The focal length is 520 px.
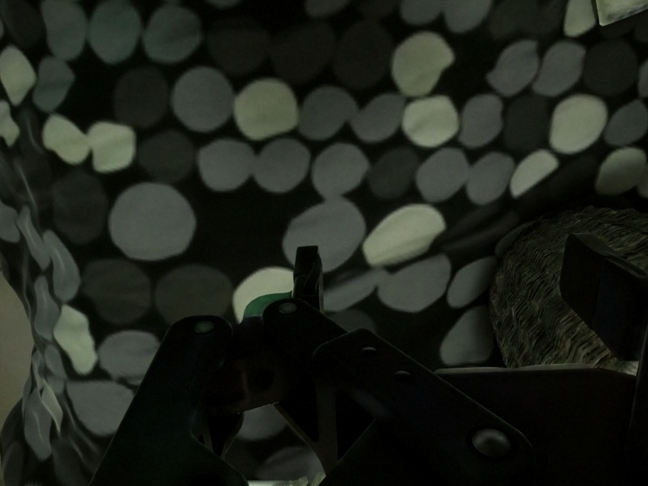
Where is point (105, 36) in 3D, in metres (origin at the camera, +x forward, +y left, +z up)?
(0.433, 0.183, 0.172)

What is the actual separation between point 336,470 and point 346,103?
409 mm

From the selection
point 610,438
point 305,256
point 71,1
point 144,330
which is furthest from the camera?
point 144,330

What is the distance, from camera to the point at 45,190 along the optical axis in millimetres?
521

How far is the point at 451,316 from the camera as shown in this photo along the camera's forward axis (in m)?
0.59

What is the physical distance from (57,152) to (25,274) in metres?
0.25

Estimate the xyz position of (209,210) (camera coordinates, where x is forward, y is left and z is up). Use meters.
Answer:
(0.484, 0.108, 0.031)

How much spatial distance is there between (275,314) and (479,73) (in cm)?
42.8

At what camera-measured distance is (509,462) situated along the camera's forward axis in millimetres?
67

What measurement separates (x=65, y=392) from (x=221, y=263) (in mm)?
282

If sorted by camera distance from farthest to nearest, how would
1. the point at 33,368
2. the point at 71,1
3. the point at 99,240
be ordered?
the point at 33,368 > the point at 99,240 > the point at 71,1

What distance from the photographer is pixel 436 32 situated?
0.44m

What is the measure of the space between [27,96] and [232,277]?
0.846 feet

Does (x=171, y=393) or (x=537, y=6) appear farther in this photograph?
(x=537, y=6)

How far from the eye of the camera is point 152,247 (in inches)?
19.74

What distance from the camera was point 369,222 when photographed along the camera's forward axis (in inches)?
19.97

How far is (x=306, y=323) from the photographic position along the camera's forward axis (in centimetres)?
11.0

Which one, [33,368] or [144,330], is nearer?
[144,330]

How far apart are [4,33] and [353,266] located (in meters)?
0.40

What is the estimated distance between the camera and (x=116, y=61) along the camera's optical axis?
43.5 centimetres

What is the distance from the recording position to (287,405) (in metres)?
0.12

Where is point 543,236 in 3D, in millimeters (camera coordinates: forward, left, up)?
(526, -222, 6)

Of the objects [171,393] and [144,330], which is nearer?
[171,393]
